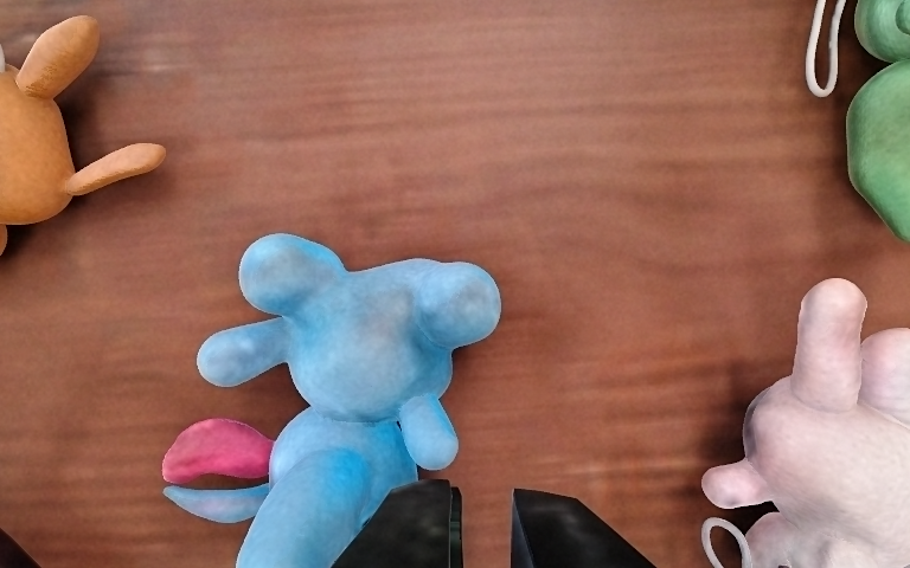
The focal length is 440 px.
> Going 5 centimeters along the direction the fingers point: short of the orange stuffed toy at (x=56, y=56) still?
No
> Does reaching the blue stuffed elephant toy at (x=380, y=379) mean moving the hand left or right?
Left
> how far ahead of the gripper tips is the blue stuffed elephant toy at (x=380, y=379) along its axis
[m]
0.009 meters
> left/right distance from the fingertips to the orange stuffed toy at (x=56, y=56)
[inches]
Left by 4.0 inches
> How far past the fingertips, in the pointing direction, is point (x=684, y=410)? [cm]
4.3 centimeters
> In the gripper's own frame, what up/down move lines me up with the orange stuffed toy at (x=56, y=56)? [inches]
Up by 4.0 inches
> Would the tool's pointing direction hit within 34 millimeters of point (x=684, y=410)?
No
